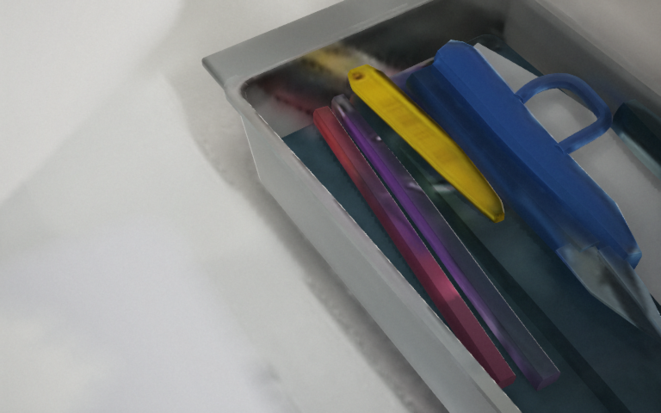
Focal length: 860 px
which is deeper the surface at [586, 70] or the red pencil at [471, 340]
the surface at [586, 70]
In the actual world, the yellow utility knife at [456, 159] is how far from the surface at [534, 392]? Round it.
8 cm
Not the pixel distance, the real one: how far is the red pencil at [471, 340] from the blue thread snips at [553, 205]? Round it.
5 cm
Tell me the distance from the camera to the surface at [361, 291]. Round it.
27 cm
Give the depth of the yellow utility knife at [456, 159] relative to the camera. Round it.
29 cm
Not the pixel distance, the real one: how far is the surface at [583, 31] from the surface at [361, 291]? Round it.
12 cm
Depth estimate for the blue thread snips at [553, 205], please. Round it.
27 cm
